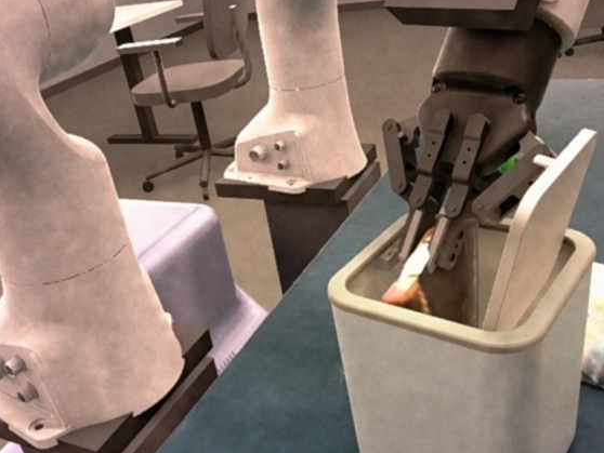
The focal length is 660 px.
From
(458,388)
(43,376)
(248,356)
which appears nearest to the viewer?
(458,388)

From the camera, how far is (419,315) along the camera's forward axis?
387 mm

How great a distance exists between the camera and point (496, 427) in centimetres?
38.5

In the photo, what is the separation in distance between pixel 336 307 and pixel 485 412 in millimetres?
108

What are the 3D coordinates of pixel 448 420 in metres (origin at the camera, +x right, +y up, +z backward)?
(0.090, -0.118, -0.403)

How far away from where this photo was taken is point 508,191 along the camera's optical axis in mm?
407

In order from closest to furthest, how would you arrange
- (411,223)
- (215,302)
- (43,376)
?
(411,223)
(43,376)
(215,302)

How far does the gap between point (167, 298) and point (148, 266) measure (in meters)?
0.052

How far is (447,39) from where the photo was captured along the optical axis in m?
0.442

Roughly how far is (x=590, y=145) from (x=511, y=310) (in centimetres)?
10.8

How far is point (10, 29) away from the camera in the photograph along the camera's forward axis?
0.428 meters

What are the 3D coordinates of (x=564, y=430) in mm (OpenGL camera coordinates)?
(182, -142, -459)

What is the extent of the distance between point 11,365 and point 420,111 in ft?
1.288

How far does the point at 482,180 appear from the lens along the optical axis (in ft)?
1.429

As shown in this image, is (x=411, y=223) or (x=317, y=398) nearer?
(x=411, y=223)

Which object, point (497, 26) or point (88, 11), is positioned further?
point (88, 11)

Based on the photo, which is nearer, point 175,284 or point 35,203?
point 35,203

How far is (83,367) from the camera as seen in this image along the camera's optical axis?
54.6 centimetres

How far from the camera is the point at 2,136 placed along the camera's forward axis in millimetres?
441

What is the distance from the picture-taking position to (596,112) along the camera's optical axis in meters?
1.080

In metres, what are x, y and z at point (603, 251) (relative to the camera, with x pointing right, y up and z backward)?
(0.327, -0.027, -0.717)

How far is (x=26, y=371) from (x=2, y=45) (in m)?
0.283

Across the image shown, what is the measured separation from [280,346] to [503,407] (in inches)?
12.26
